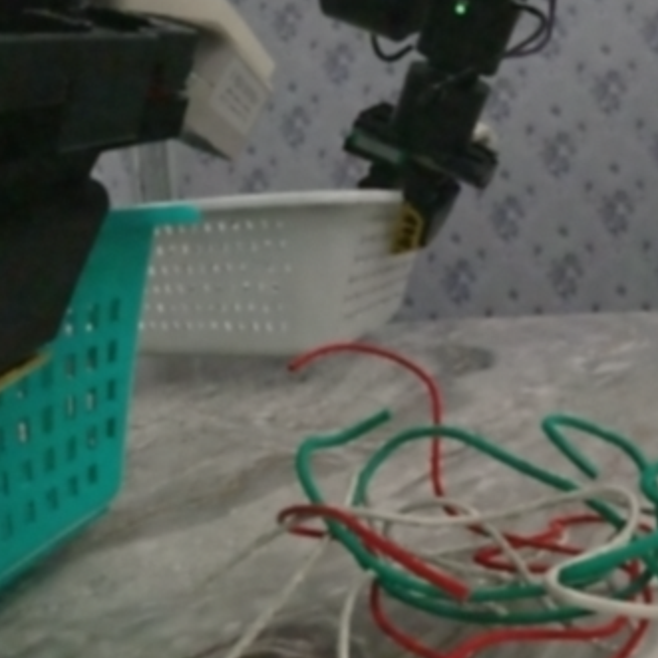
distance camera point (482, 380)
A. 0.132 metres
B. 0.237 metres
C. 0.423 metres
C. 0.423 metres
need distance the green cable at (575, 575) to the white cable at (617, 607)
0.009 metres
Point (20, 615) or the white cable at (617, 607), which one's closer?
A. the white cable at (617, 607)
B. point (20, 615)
A. the white cable at (617, 607)
